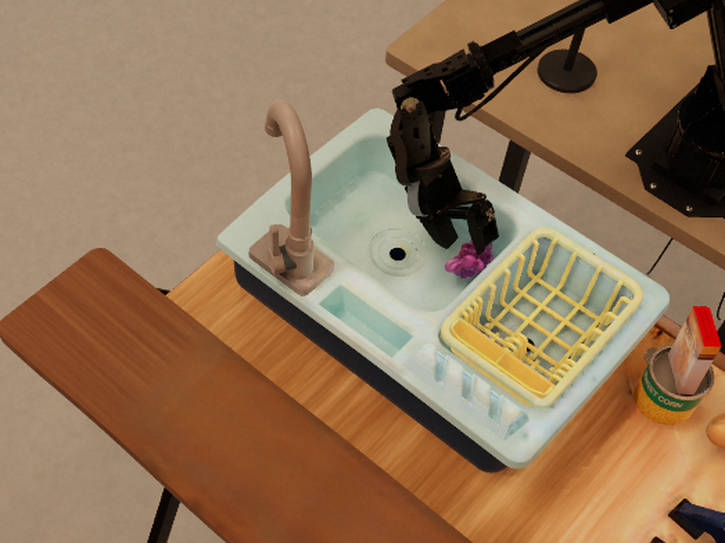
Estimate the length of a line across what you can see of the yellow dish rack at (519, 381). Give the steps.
Actual size ≈ 13.1 cm
Opposite edges: (493, 271), (593, 360)
Size in the image = sqrt((593 - 493)^2 + (360 - 271)^2) = 134 px
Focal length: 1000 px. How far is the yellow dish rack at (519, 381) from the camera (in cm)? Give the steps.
Depth = focal length * actual size / size in the image = 1000 * 13.1 / 134 = 97.8 cm
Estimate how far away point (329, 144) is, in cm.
110.0
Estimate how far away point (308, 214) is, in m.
0.917
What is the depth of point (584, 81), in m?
1.290
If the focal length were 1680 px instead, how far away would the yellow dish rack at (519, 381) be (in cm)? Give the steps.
Depth = focal length * actual size / size in the image = 1680 * 13.1 / 134 = 164.2 cm
